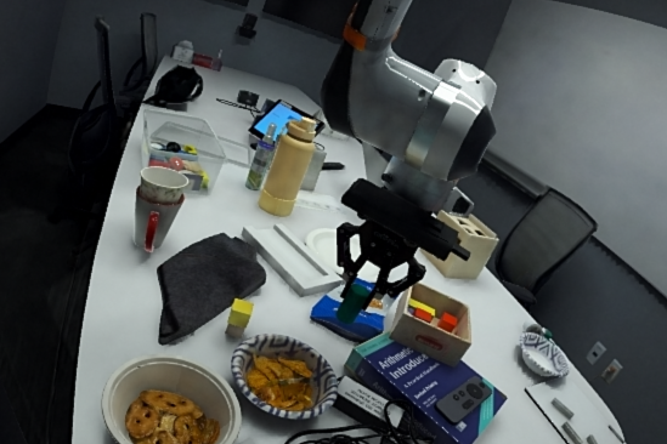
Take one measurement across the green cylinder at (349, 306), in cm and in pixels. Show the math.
True span ≈ 6.2 cm
Endpoints: (342, 322), (361, 285)
Apparent span = √((361 − 342)² + (322 − 285)²) = 42 px
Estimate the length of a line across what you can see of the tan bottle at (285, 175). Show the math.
True span ≈ 21.1 cm
Endpoints: (271, 214), (299, 137)
Apparent span = √((299 − 271)² + (214 − 137)²) = 82 px
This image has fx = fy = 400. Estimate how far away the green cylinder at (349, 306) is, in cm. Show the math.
Depth = focal length × true span / apparent span = 400 × 6.2 / 42 = 59.0 cm
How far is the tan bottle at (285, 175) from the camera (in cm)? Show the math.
Depth = focal length × true span / apparent span = 400 × 21.1 / 82 = 102.9 cm
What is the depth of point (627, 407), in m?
1.389
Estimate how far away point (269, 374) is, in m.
0.522
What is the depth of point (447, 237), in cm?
41.0
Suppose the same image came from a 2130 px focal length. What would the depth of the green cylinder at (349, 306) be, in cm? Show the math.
Depth = focal length × true span / apparent span = 2130 × 6.2 / 42 = 314.4 cm
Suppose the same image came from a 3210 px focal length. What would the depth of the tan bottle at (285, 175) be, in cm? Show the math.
Depth = focal length × true span / apparent span = 3210 × 21.1 / 82 = 826.0 cm
